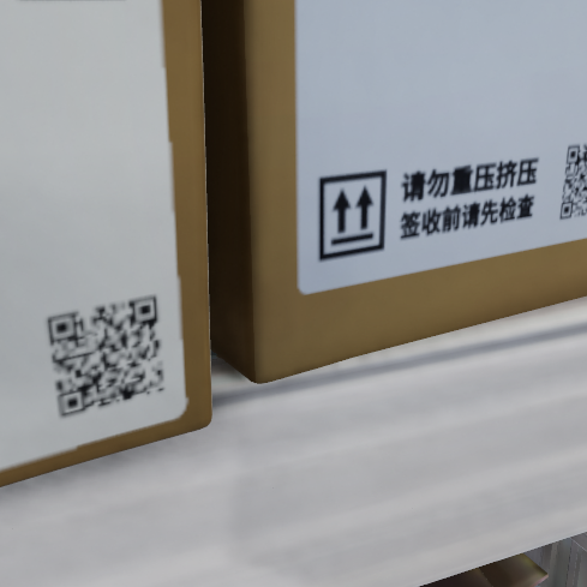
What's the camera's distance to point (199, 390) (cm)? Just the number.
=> 10.0
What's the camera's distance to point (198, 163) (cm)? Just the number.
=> 9.1
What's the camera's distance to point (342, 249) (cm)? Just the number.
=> 11.8
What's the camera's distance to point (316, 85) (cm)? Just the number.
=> 10.7
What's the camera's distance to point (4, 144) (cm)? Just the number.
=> 7.9
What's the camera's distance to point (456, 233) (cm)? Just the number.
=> 12.9
